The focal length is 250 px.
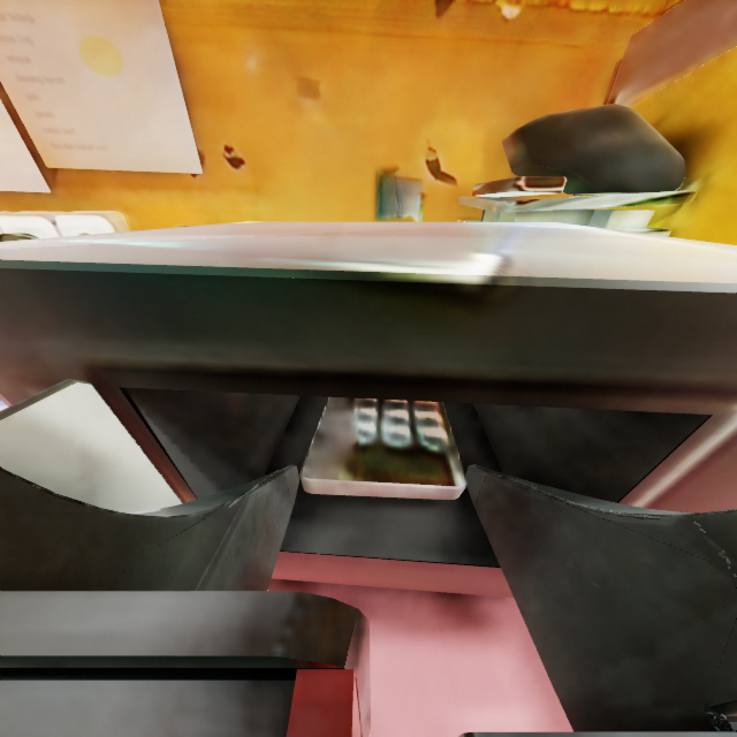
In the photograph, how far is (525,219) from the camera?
26.8 centimetres

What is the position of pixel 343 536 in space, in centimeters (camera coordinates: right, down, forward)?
(-1.2, 7.8, 11.7)

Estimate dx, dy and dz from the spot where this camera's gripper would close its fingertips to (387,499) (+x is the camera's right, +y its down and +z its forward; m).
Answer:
(0.003, 0.022, 0.006)

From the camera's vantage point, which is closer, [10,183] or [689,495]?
[689,495]

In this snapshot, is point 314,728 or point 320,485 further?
point 320,485

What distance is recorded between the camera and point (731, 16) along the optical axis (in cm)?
22.1

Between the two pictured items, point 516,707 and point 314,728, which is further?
point 516,707

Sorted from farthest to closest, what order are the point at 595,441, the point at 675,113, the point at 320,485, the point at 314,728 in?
the point at 675,113 → the point at 320,485 → the point at 595,441 → the point at 314,728

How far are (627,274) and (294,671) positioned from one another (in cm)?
6.8

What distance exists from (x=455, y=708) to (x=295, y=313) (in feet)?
0.532

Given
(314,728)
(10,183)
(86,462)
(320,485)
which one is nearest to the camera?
(314,728)

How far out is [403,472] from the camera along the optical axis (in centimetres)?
11.4

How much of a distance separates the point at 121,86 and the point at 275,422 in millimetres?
528

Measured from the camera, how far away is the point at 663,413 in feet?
0.211

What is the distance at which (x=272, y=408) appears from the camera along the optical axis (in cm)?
14.9

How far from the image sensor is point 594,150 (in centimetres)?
25.6

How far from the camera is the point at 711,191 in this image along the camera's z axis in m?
0.221

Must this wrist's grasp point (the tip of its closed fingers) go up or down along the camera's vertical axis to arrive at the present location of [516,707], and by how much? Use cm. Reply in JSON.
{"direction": "down", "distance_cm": 8.9}

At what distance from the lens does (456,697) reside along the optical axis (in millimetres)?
102

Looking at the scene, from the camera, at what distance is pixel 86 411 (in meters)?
0.057

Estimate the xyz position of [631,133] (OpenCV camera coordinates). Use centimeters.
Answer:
(26.6, -23.8, 25.4)

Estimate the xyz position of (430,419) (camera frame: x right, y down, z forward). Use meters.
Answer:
(0.036, 0.030, 0.149)

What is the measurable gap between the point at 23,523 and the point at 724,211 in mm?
414

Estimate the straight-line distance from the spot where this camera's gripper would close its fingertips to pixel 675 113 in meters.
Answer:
0.449

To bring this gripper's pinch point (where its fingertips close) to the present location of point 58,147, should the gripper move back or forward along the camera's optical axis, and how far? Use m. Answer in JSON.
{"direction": "forward", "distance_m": 0.239}

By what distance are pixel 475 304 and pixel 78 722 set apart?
0.053 m

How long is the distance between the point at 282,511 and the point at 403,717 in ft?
0.298
